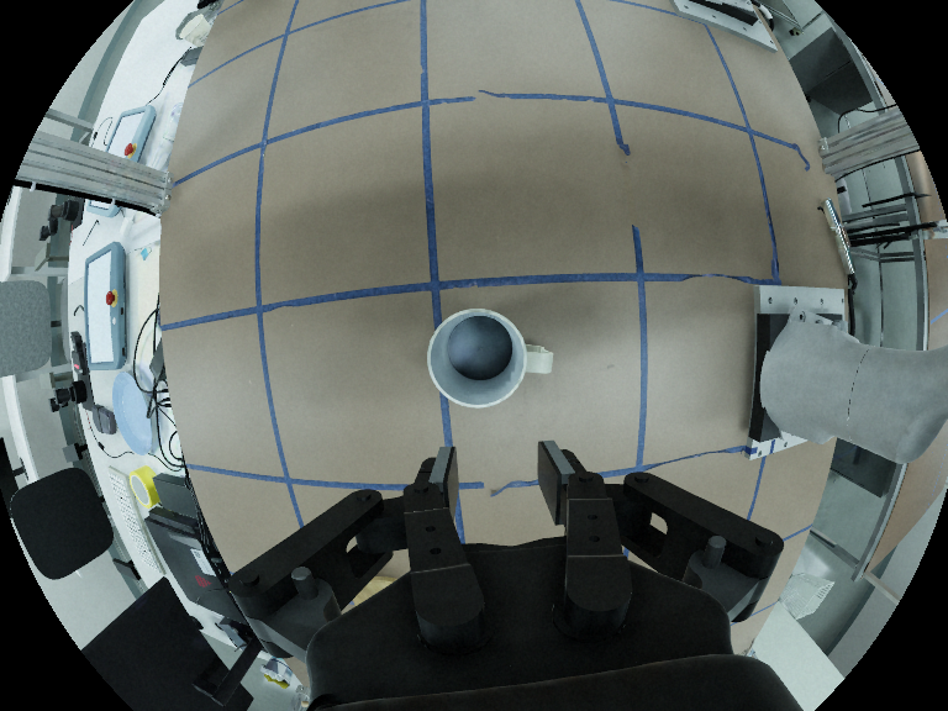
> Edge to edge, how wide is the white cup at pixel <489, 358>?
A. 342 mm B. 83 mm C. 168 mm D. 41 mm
B
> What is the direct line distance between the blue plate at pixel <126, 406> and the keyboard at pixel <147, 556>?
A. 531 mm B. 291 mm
A
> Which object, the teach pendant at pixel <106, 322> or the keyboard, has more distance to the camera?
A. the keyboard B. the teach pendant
A
